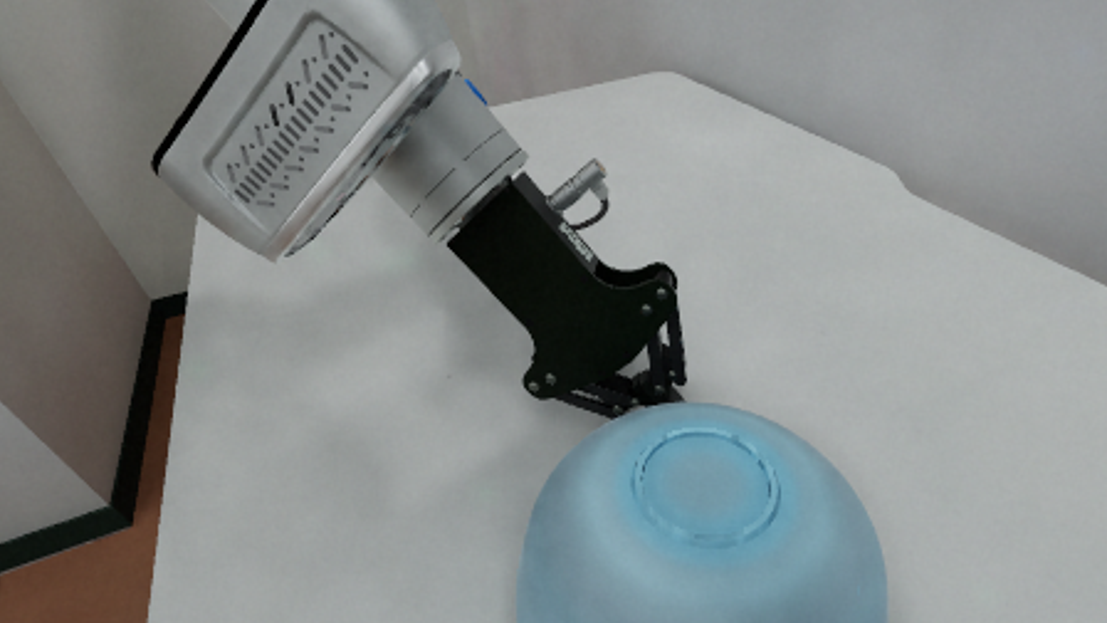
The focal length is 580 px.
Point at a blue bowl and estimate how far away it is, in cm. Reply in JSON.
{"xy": [700, 604], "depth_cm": 17.1}
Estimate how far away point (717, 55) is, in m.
0.700
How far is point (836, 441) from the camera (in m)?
0.300
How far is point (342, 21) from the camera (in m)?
0.139
